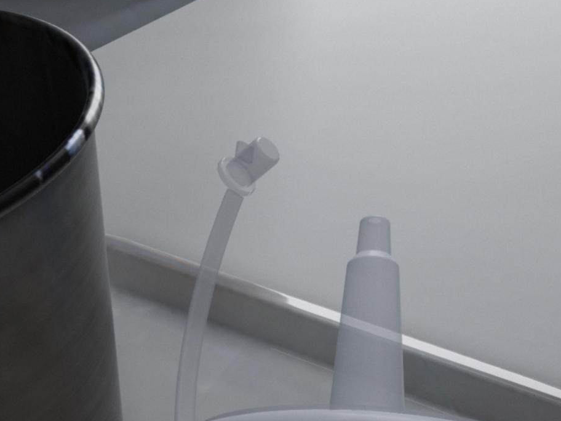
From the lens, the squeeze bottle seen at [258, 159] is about 7 inches away.
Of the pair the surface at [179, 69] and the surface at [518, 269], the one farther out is the surface at [179, 69].
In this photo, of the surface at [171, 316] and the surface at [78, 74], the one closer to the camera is the surface at [78, 74].
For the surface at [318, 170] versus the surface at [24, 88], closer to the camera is the surface at [24, 88].
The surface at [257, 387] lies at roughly 10 inches from the camera.
